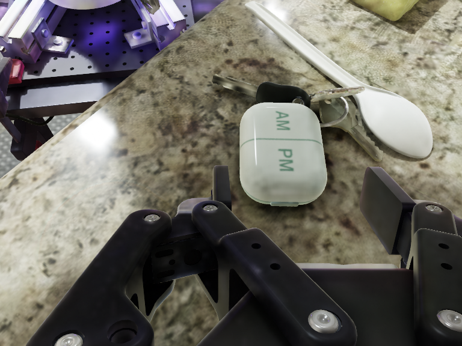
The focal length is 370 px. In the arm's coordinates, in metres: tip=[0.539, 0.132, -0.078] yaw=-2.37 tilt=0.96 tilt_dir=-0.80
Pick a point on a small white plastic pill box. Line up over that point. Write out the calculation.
Small white plastic pill box: pixel (272, 132)
Spot straight below the gripper: (290, 187)
Error right in the picture ≈ -0.007 m
Error up in the picture ≈ 0.031 m
Picture right, in the arm's axes = (cos(yaw), sin(yaw)) = (cos(-2.37), sin(-2.37)) = (-0.717, -0.697)
Picture up, in the arm's axes = (-sin(yaw), cos(yaw)) = (0.697, -0.717)
Move = error right × picture right + error up × picture up = -0.007 × (-0.717, -0.697) + 0.031 × (0.697, -0.717) = (0.027, -0.017) m
New position = tip + move = (0.539, 0.132) + (0.027, -0.017) = (0.566, 0.115) m
Distance to move = √(0.027² + (-0.017)²) = 0.032 m
Already lined up (within 0.02 m)? 0.032 ≥ 0.02, so no
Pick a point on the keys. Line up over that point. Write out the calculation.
Keys: pixel (346, 117)
Spot straight below the gripper: (290, 187)
Error right in the picture ≈ 0.040 m
Error up in the picture ≈ 0.055 m
Picture right, in the arm's axes = (cos(yaw), sin(yaw)) = (cos(-2.37), sin(-2.37)) = (-0.717, -0.697)
Picture up, in the arm's axes = (-sin(yaw), cos(yaw)) = (0.697, -0.717)
Move = error right × picture right + error up × picture up = 0.040 × (-0.717, -0.697) + 0.055 × (0.697, -0.717) = (0.010, -0.067) m
New position = tip + move = (0.539, 0.132) + (0.010, -0.067) = (0.549, 0.065) m
Distance to move = √(0.010² + (-0.067)²) = 0.068 m
Already lined up (within 0.02 m)? 0.068 ≥ 0.02, so no
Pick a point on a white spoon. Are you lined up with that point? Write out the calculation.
White spoon: pixel (415, 141)
Spot straight below the gripper: (290, 187)
Error right in the picture ≈ 0.076 m
Error up in the picture ≈ 0.036 m
Picture right, in the arm's axes = (cos(yaw), sin(yaw)) = (cos(-2.37), sin(-2.37)) = (-0.717, -0.697)
Picture up, in the arm's axes = (-sin(yaw), cos(yaw)) = (0.697, -0.717)
Move = error right × picture right + error up × picture up = 0.076 × (-0.717, -0.697) + 0.036 × (0.697, -0.717) = (-0.029, -0.079) m
New position = tip + move = (0.539, 0.132) + (-0.029, -0.079) = (0.510, 0.053) m
Distance to move = √((-0.029)² + (-0.079)²) = 0.084 m
Lined up (within 0.02 m)? 0.084 ≥ 0.02, so no
